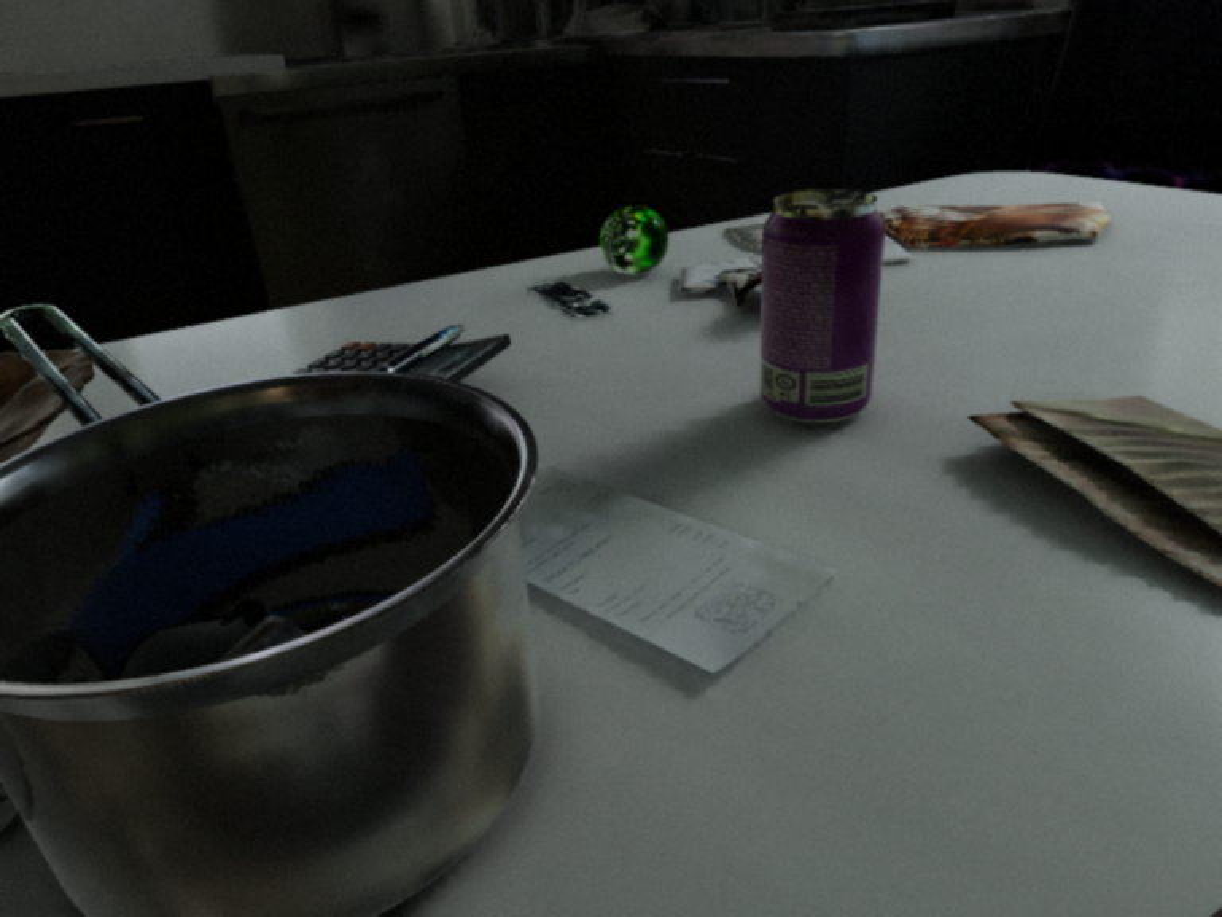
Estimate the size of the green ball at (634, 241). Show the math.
True size ≈ 6.2 cm
Opposite edges: (634, 205), (634, 275)
Size in the image = 275 - 205 = 70 px
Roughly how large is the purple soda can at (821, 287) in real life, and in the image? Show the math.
True size ≈ 13.3 cm
Opposite edges: (818, 421), (824, 189)
Size in the image = √((824 - 818)² + (421 - 189)²) = 232 px
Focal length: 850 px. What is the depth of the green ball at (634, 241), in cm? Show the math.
Depth = focal length × true size / size in the image = 850 × 6.2 / 70 = 75.3 cm
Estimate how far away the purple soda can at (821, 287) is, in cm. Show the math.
Depth = focal length × true size / size in the image = 850 × 13.3 / 232 = 48.7 cm
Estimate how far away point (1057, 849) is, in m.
0.243
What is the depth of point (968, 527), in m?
0.392
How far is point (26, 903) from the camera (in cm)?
24.9
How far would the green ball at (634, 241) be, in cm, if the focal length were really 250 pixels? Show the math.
Depth = focal length × true size / size in the image = 250 × 6.2 / 70 = 22.1 cm
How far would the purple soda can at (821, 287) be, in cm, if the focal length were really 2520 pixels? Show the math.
Depth = focal length × true size / size in the image = 2520 × 13.3 / 232 = 144.5 cm
